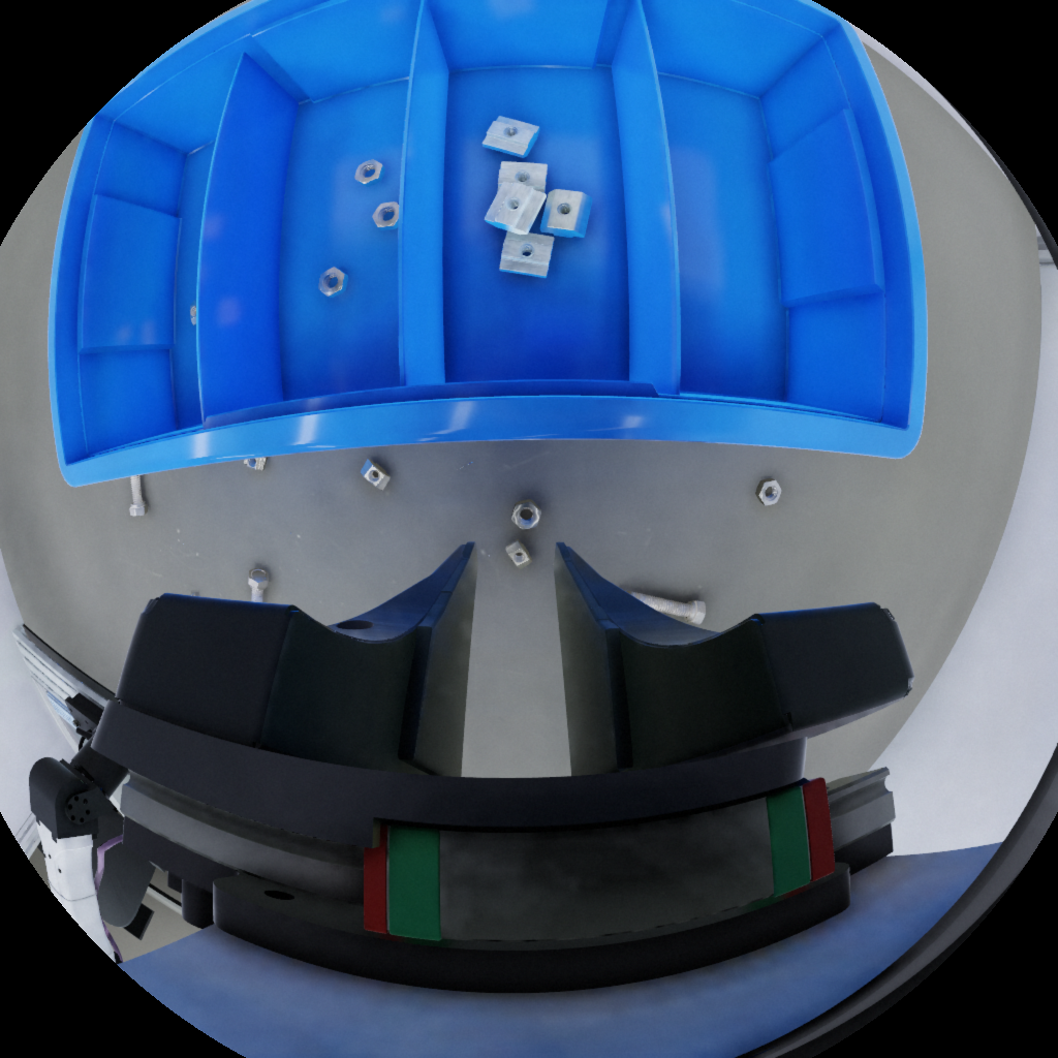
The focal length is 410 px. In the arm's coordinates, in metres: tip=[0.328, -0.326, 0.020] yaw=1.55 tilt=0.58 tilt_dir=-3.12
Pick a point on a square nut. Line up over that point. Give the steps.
Square nut: at (506, 218)
Spot straight below the gripper: (520, 494)
Error right in the image: about -0.006 m
Error up in the image: about 0.119 m
Image right, in the arm's axes = (cos(yaw), sin(yaw)) = (cos(1.55), sin(1.55)) = (0.021, 1.000)
Image up, in the arm's axes = (-sin(yaw), cos(yaw)) = (-1.000, 0.021)
Move = error right * image right + error up * image up = -0.006 * (0.021, 1.000) + 0.119 * (-1.000, 0.021) = (-0.119, -0.004) m
New position = tip + move = (0.328, -0.326) + (-0.119, -0.004) = (0.209, -0.330) m
Length of the move = sqrt((-0.119)^2 + (-0.004)^2) = 0.119 m
Lined up to begin with (within 0.02 m)? 0.119 >= 0.02, so no
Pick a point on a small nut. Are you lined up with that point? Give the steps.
Small nut: at (514, 252)
Spot straight below the gripper: (520, 494)
Error right in the image: about -0.004 m
Error up in the image: about 0.106 m
Image right, in the arm's axes = (cos(yaw), sin(yaw)) = (cos(1.55), sin(1.55)) = (0.021, 1.000)
Image up, in the arm's axes = (-sin(yaw), cos(yaw)) = (-1.000, 0.021)
Move = error right * image right + error up * image up = -0.004 * (0.021, 1.000) + 0.106 * (-1.000, 0.021) = (-0.106, -0.002) m
New position = tip + move = (0.328, -0.326) + (-0.106, -0.002) = (0.222, -0.328) m
Length of the move = sqrt((-0.106)^2 + (-0.002)^2) = 0.106 m
Lined up (within 0.02 m)? 0.106 >= 0.02, so no
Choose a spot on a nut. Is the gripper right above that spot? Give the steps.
Nut: at (503, 128)
Spot straight below the gripper: (520, 494)
Error right in the image: about -0.010 m
Error up in the image: about 0.171 m
Image right, in the arm's axes = (cos(yaw), sin(yaw)) = (cos(1.55), sin(1.55)) = (0.021, 1.000)
Image up, in the arm's axes = (-sin(yaw), cos(yaw)) = (-1.000, 0.021)
Move = error right * image right + error up * image up = -0.010 * (0.021, 1.000) + 0.171 * (-1.000, 0.021) = (-0.171, -0.006) m
New position = tip + move = (0.328, -0.326) + (-0.171, -0.006) = (0.157, -0.332) m
Length of the move = sqrt((-0.171)^2 + (-0.006)^2) = 0.171 m
Lined up (within 0.02 m)? 0.171 >= 0.02, so no
